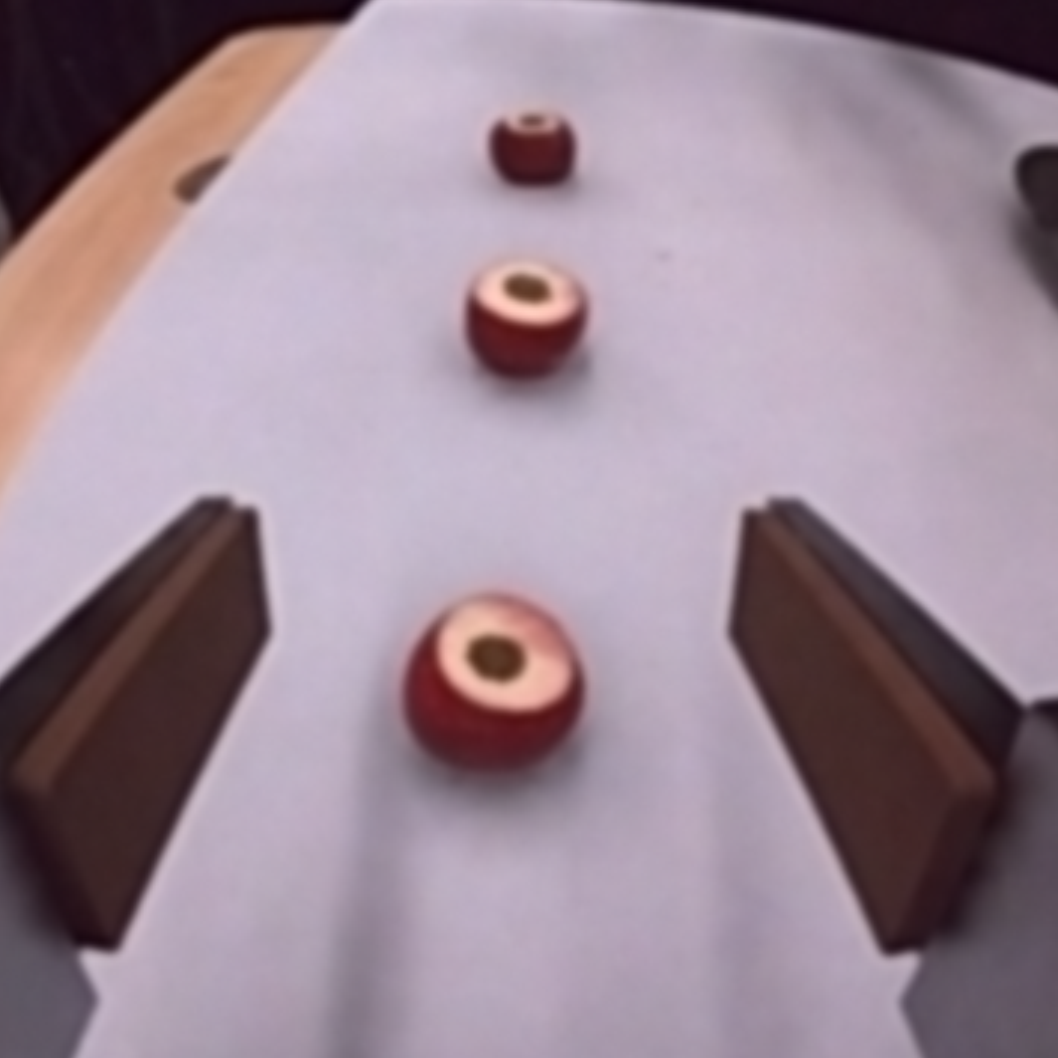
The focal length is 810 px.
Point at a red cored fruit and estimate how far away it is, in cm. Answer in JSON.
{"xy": [496, 716], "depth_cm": 11.9}
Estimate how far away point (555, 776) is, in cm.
13.1
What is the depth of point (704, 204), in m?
0.253
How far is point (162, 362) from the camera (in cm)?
19.9
